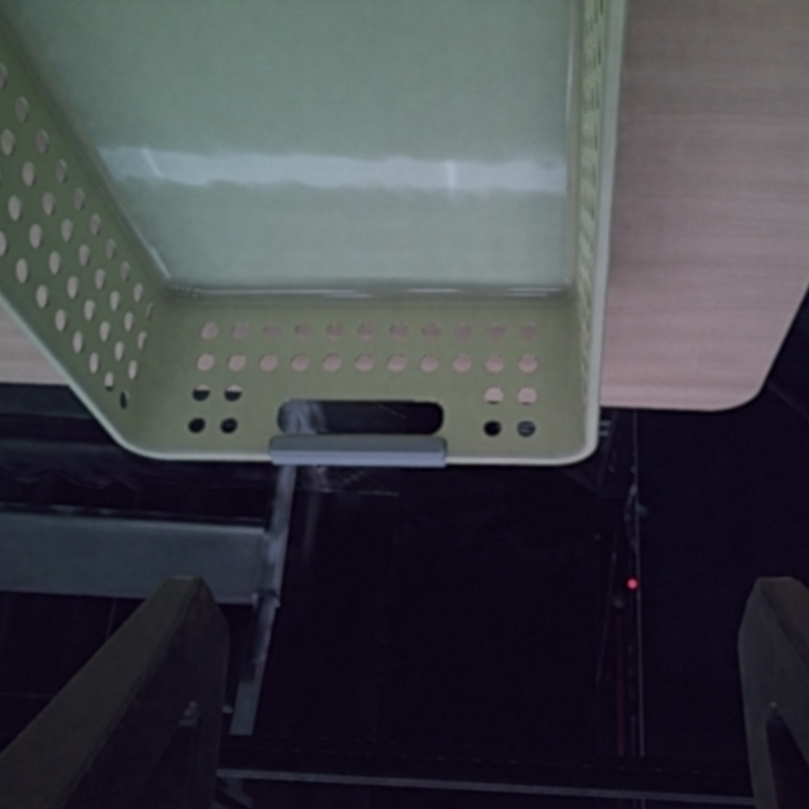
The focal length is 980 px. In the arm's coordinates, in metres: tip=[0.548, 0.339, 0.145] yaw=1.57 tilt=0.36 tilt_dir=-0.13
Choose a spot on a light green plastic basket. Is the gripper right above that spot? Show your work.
Light green plastic basket: at (333, 184)
Spot straight below the gripper: above the picture
Gap right in the picture ≈ -0.074 m
Gap up in the picture ≈ -0.181 m
Picture right, in the arm's axes = (cos(yaw), sin(yaw)) = (cos(1.57), sin(1.57)) = (0.001, 1.000)
Picture up, in the arm's axes = (-sin(yaw), cos(yaw)) = (-1.000, 0.001)
Move = gap right × picture right + gap up × picture up = -0.074 × (0.001, 1.000) + (-0.181) × (-1.000, 0.001) = (0.181, -0.074) m
New position = tip + move = (0.548, 0.339) + (0.181, -0.074) = (0.729, 0.265) m
Distance to move = √(0.181² + (-0.074)²) = 0.196 m
Lined up (within 0.02 m)? 0.196 ≥ 0.02, so no
